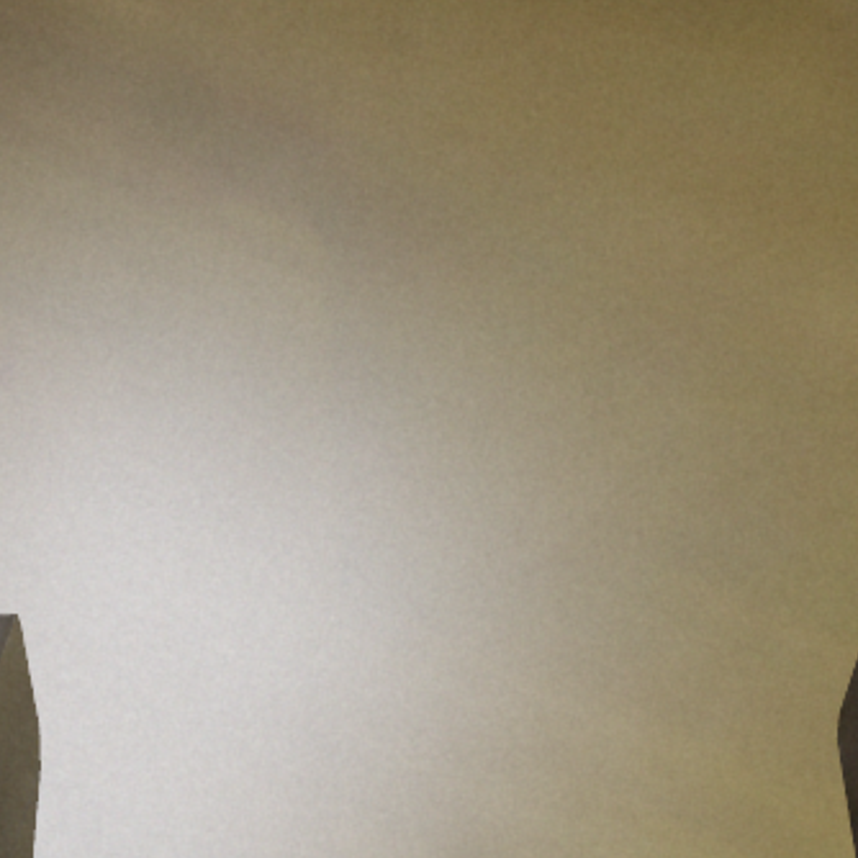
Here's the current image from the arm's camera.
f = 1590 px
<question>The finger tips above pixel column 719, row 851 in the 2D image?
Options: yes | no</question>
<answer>yes</answer>
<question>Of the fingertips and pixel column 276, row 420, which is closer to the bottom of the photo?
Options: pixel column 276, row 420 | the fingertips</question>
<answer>the fingertips</answer>
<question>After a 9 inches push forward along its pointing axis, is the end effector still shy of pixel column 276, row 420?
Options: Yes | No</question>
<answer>No</answer>
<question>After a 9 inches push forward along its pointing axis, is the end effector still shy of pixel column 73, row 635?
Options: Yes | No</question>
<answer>No</answer>
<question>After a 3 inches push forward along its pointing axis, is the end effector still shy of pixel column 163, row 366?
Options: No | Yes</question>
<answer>Yes</answer>
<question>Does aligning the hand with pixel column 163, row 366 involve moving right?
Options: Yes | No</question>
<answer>No</answer>
